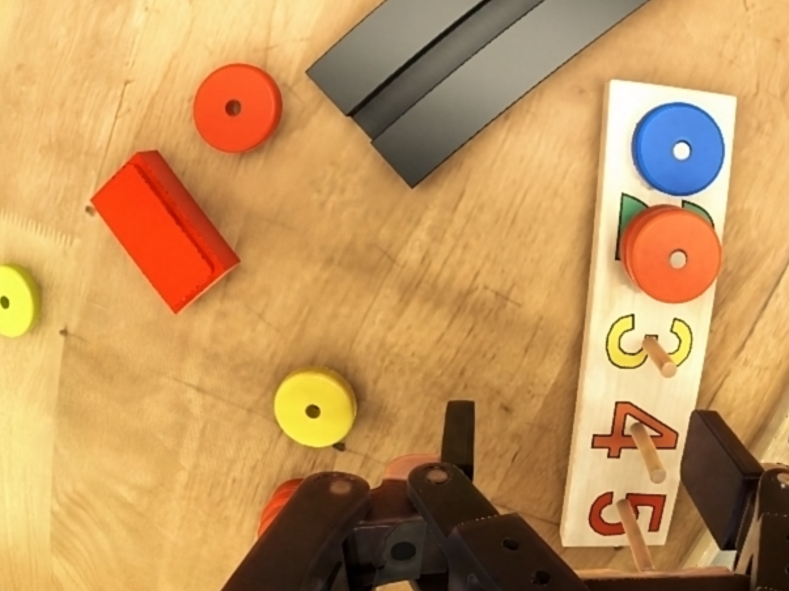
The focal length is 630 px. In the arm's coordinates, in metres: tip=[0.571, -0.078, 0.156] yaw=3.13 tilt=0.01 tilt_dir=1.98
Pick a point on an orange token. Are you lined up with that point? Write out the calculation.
Orange token: at (657, 271)
Where the gripper would land: (536, 316)
Gap right in the picture ≈ 0.040 m
Gap up in the picture ≈ 0.030 m
Picture right, in the arm's axes = (cos(yaw), sin(yaw)) = (cos(3.13), sin(3.13)) = (-1.000, 0.012)
Picture up, in the arm's axes = (-sin(yaw), cos(yaw)) = (-0.012, -1.000)
Move = gap right · picture right + gap up · picture up = 0.040 · (-1.000, 0.012) + 0.030 · (-0.012, -1.000) = (-0.040, -0.030) m
Target = tip + move = (0.571, -0.078) + (-0.040, -0.030) = (0.531, -0.108) m
Distance to move = √((-0.040)² + (-0.030)²) = 0.050 m
Lined up (within 0.02 m)? 0.050 ≥ 0.02, so no
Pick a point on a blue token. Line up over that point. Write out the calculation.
Blue token: at (688, 175)
Where the gripper would land: (536, 316)
Gap right in the picture ≈ 0.051 m
Gap up in the picture ≈ 0.068 m
Picture right, in the arm's axes = (cos(yaw), sin(yaw)) = (cos(3.13), sin(3.13)) = (-1.000, 0.012)
Picture up, in the arm's axes = (-sin(yaw), cos(yaw)) = (-0.012, -1.000)
Move = gap right · picture right + gap up · picture up = 0.051 · (-1.000, 0.012) + 0.068 · (-0.012, -1.000) = (-0.052, -0.067) m
Target = tip + move = (0.571, -0.078) + (-0.052, -0.067) = (0.519, -0.145) m
Distance to move = √((-0.052)² + (-0.067)²) = 0.085 m
Lined up already (within 0.02 m)? 0.085 ≥ 0.02, so no
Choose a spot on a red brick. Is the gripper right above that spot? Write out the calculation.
Red brick: at (138, 202)
Where the gripper would land: (536, 316)
Gap right in the picture ≈ -0.165 m
Gap up in the picture ≈ 0.051 m
Picture right, in the arm's axes = (cos(yaw), sin(yaw)) = (cos(3.13), sin(3.13)) = (-1.000, 0.012)
Picture up, in the arm's axes = (-sin(yaw), cos(yaw)) = (-0.012, -1.000)
Move = gap right · picture right + gap up · picture up = -0.165 · (-1.000, 0.012) + 0.051 · (-0.012, -1.000) = (0.164, -0.053) m
Target = tip + move = (0.571, -0.078) + (0.164, -0.053) = (0.735, -0.131) m
Distance to move = √(0.164² + (-0.053)²) = 0.172 m
Lined up (within 0.02 m)? 0.172 ≥ 0.02, so no
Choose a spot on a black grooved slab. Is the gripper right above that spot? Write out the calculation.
Black grooved slab: at (421, 59)
Where the gripper would land: (536, 316)
Gap right in the picture ≈ -0.052 m
Gap up in the picture ≈ 0.105 m
Picture right, in the arm's axes = (cos(yaw), sin(yaw)) = (cos(3.13), sin(3.13)) = (-1.000, 0.012)
Picture up, in the arm's axes = (-sin(yaw), cos(yaw)) = (-0.012, -1.000)
Move = gap right · picture right + gap up · picture up = -0.052 · (-1.000, 0.012) + 0.105 · (-0.012, -1.000) = (0.051, -0.106) m
Target = tip + move = (0.571, -0.078) + (0.051, -0.106) = (0.622, -0.184) m
Distance to move = √(0.051² + (-0.106)²) = 0.118 m
Lined up (within 0.02 m)? 0.118 ≥ 0.02, so no
